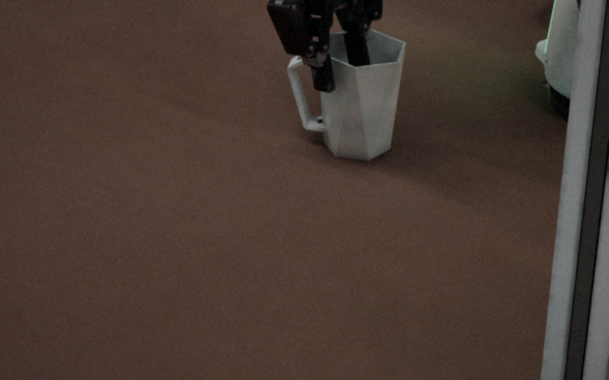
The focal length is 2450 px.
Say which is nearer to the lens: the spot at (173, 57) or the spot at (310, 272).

spot at (310, 272)

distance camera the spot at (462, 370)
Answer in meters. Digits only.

2.03

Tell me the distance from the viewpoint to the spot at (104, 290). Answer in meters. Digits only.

2.12

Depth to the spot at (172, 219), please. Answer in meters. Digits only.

2.23

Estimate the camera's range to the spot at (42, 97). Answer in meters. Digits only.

2.43

